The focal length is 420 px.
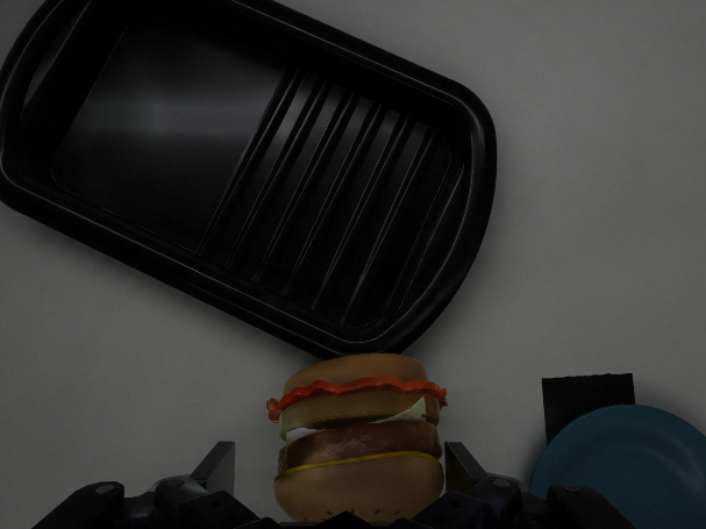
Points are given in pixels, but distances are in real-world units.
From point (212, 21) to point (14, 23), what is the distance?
0.120 metres

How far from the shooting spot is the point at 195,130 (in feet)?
0.768

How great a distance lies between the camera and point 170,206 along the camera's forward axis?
0.232m

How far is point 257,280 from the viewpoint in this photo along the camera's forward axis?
228 millimetres

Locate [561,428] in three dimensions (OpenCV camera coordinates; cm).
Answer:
(10.9, 8.5, 22.8)

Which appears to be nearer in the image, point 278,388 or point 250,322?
point 250,322

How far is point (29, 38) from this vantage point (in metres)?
0.205

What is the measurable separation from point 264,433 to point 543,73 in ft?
0.831

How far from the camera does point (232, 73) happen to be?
23.6 centimetres

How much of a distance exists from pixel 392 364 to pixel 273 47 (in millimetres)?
180

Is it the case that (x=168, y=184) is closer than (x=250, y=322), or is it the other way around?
(x=250, y=322)

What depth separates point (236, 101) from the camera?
0.235 m

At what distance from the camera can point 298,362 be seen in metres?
0.229

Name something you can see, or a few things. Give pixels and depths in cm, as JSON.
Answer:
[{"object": "black roasting pan", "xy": [343, 181], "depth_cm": 23.1}]

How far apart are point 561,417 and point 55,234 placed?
291 mm

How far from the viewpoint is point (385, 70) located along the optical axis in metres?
0.207

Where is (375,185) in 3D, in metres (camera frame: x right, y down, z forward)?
(0.012, -0.044, 0.231)
